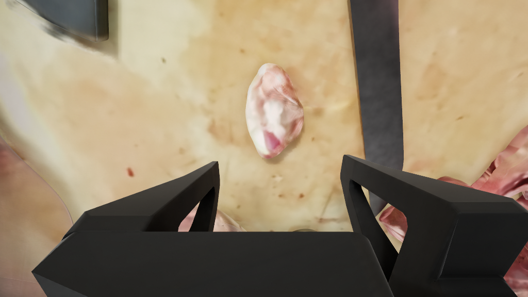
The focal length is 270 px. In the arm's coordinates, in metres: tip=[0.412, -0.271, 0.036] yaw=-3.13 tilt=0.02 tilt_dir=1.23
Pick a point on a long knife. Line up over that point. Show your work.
Long knife: pixel (381, 103)
Spot straight below the gripper: (277, 132)
Gap right in the image ≈ 0.071 m
Gap up in the image ≈ 0.015 m
Image right, in the arm's axes = (cos(yaw), sin(yaw)) = (cos(-3.13), sin(-3.13)) = (-1.000, -0.012)
Image up, in the arm's axes = (-sin(yaw), cos(yaw)) = (0.012, -1.000)
Move = gap right · image right + gap up · image up = 0.071 · (-1.000, -0.012) + 0.015 · (0.012, -1.000) = (-0.071, -0.016) m
Goal = tip + move = (0.412, -0.271) + (-0.071, -0.016) = (0.341, -0.287) m
Distance to move = √((-0.071)² + (-0.016)²) = 0.073 m
Already lined up (within 0.02 m)? 0.073 ≥ 0.02, so no
